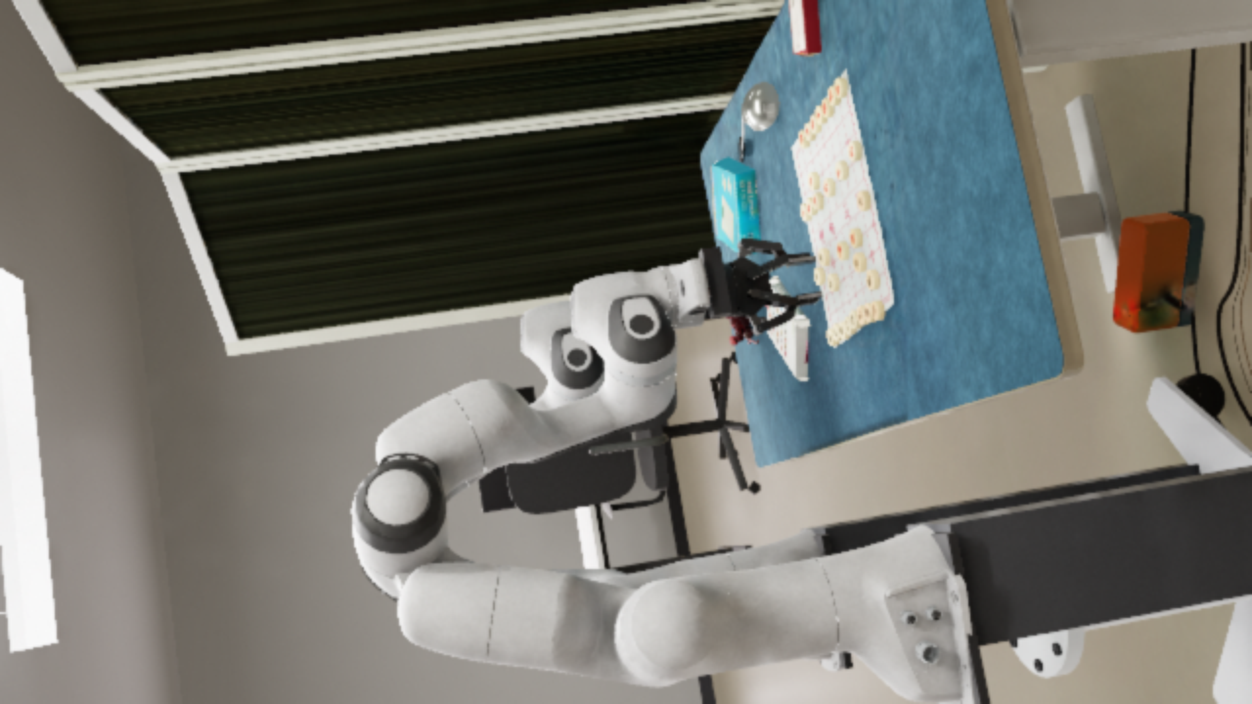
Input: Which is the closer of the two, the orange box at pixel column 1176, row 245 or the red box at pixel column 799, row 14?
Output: the red box
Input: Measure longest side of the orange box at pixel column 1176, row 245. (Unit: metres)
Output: 0.20 m
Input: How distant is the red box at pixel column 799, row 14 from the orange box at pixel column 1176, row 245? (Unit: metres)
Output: 0.88 m
